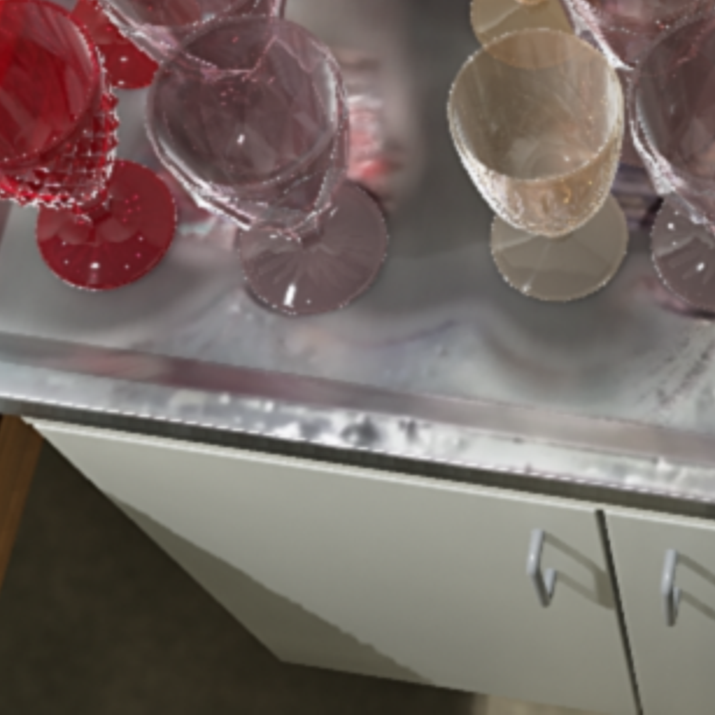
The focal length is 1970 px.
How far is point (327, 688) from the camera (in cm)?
188.3
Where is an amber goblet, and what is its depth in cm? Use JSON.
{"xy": [543, 166], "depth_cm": 97.2}
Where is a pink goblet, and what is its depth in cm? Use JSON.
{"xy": [245, 126], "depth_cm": 95.1}
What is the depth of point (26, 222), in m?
1.043
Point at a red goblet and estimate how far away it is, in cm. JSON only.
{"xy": [36, 136], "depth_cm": 97.1}
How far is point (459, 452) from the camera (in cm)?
96.5
